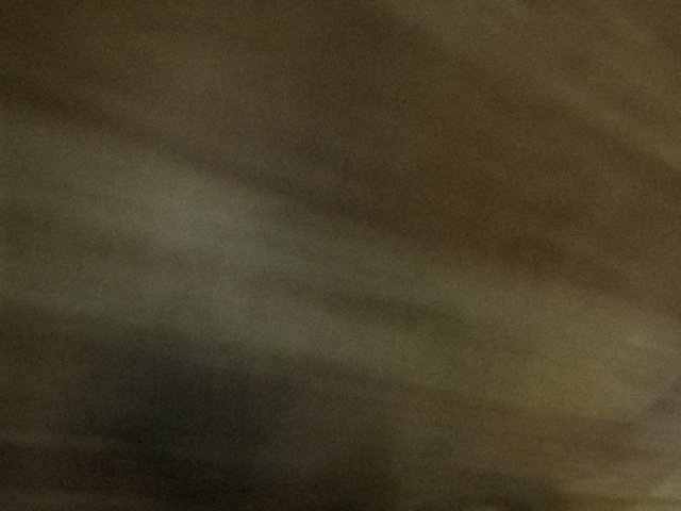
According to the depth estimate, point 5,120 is 7.9 cm from the camera.
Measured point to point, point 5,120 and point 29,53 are 0.8 cm apart.
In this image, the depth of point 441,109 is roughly 9.5 cm.
